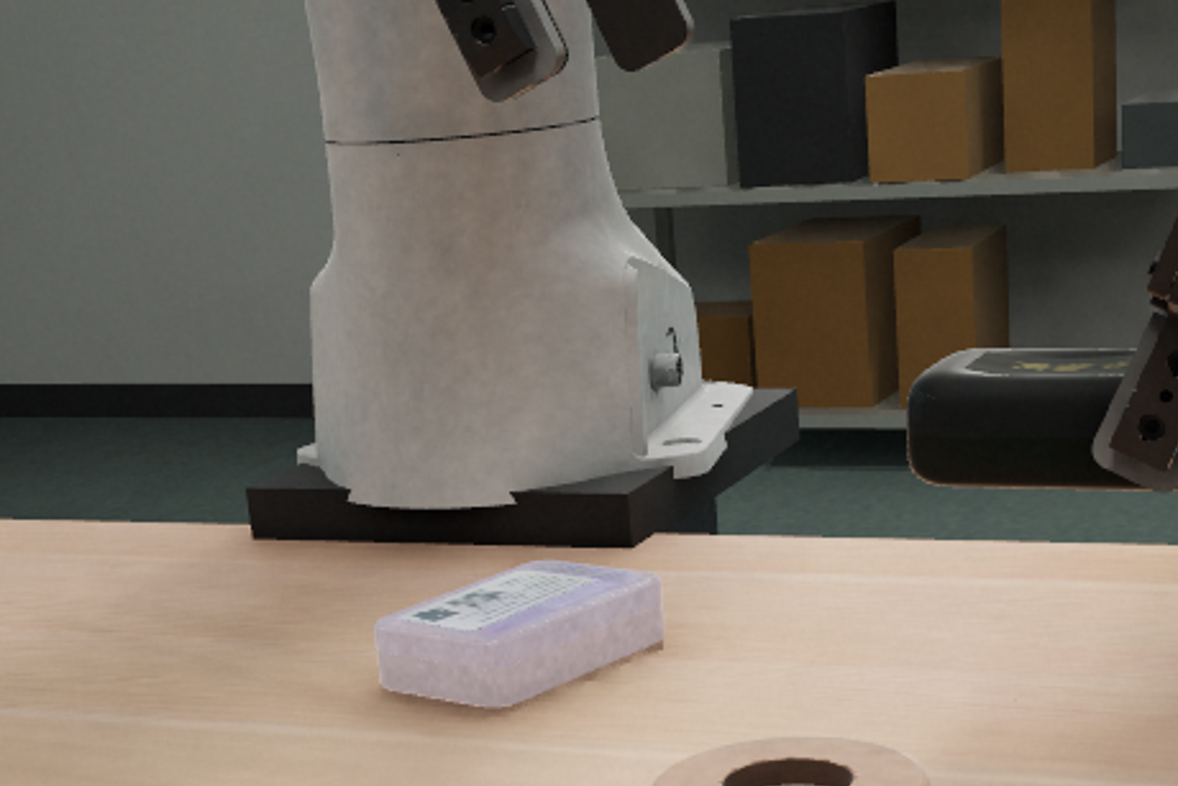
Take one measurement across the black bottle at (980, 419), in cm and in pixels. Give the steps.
Actual span ~ 4.7 cm
Opposite edges: (906, 419), (1103, 419)
Span in pixels = 1103 - 906 = 197 px
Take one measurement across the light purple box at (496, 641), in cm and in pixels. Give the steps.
Actual span ~ 9.8 cm
Opposite edges: (381, 685), (660, 580)
Span in pixels = sqrt((660 - 381)**2 + (685 - 580)**2) = 298 px
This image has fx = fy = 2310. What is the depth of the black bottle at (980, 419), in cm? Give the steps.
Depth = focal length * actual span / span in pixels = 2310 * 4.7 / 197 = 55.1 cm
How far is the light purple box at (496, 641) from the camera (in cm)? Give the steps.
Depth = focal length * actual span / span in pixels = 2310 * 9.8 / 298 = 76.0 cm
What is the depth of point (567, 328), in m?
0.902
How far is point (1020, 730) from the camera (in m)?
0.655
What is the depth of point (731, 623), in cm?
78.1
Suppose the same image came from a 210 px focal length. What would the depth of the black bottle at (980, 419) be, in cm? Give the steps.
Depth = focal length * actual span / span in pixels = 210 * 4.7 / 197 = 5.0 cm
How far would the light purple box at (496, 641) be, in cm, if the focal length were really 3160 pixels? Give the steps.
Depth = focal length * actual span / span in pixels = 3160 * 9.8 / 298 = 103.9 cm
